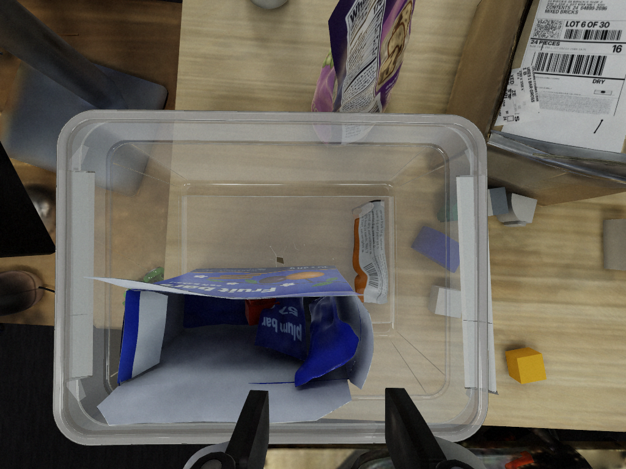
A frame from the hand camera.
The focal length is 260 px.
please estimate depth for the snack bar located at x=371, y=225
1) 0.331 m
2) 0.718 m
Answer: 1
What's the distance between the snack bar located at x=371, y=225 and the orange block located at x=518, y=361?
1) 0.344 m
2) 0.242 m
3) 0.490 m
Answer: 2
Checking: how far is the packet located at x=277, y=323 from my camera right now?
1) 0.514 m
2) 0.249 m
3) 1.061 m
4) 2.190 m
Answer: 2
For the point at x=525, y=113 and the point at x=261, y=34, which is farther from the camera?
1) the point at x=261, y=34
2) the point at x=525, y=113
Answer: 1
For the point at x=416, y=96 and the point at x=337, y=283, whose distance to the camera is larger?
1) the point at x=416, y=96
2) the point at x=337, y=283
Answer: 1
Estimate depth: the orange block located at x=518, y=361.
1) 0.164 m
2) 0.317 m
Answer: 2
